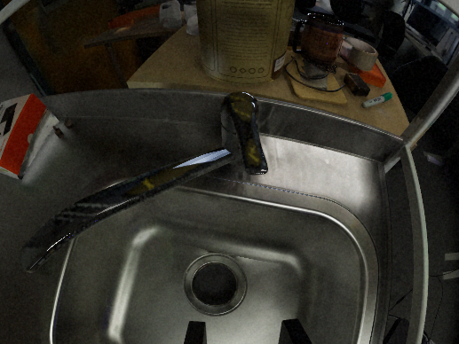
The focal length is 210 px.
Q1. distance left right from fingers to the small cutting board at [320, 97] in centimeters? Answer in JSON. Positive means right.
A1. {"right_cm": 18}

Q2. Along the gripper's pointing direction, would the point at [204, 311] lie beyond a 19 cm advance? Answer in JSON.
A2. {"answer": true}

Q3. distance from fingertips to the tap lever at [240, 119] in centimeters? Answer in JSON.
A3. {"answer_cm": 18}

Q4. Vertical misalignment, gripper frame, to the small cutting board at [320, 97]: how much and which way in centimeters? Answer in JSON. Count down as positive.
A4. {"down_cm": -24}

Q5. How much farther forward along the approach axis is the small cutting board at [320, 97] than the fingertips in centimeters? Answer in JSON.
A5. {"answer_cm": 27}

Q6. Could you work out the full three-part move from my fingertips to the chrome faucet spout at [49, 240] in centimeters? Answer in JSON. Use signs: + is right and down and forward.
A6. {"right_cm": -14, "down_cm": -3, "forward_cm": 4}

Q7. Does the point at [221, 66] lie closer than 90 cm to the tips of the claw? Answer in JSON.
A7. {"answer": true}

